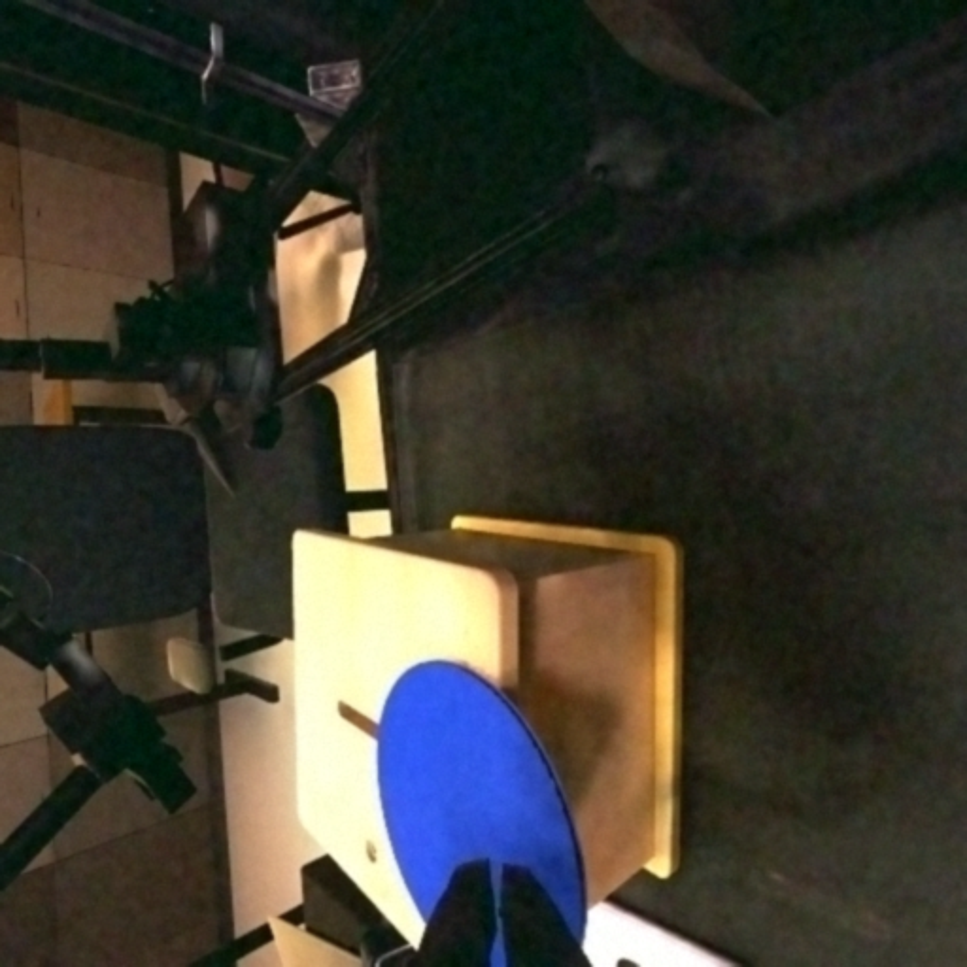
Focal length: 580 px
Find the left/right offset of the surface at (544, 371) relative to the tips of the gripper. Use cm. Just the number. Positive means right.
+2.9
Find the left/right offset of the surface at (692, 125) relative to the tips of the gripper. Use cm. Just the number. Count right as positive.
+7.3
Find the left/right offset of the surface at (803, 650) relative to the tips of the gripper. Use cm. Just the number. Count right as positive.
+11.5
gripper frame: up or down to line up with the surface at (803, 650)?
up
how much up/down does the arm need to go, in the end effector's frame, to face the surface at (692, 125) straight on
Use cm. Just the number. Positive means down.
-22.6
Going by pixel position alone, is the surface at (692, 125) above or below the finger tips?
above
